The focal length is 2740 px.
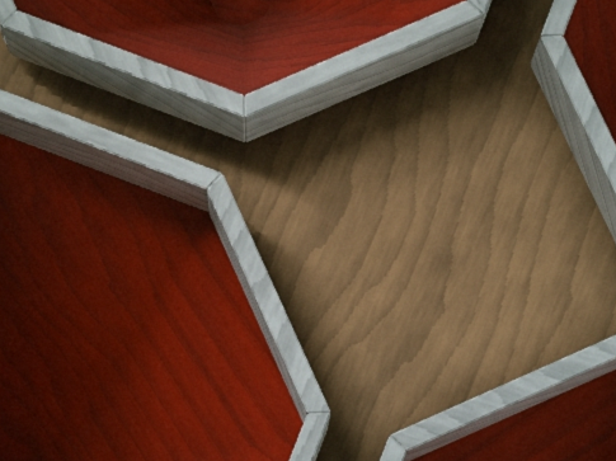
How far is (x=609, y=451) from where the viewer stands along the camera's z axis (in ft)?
1.575

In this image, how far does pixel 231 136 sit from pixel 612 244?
68 millimetres

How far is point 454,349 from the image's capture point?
0.465 meters

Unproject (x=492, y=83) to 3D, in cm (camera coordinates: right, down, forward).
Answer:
(3.2, -2.6, 47.5)

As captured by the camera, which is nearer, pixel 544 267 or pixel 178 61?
pixel 544 267

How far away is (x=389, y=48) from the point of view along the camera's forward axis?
45.1 cm

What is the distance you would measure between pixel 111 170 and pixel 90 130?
0.58 inches

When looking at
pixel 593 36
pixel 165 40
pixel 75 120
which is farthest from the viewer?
pixel 165 40

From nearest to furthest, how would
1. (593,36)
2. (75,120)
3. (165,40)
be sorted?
(75,120), (593,36), (165,40)

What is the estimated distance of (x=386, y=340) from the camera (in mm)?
465

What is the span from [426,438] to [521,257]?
0.150ft

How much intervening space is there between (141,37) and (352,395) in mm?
90

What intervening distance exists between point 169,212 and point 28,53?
0.036m

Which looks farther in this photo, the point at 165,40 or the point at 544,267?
the point at 165,40

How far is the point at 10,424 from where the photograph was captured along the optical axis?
21.18 inches

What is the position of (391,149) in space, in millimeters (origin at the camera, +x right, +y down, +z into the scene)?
(14, -14, 472)

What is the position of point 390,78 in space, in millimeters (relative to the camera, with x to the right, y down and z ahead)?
(14, -26, 467)

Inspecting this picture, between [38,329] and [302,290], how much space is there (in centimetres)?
6.7

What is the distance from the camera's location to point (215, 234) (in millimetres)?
464

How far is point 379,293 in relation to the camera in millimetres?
467

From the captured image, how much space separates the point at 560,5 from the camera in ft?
1.487

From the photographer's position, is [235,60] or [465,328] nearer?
[465,328]

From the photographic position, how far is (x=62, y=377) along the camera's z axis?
522 millimetres
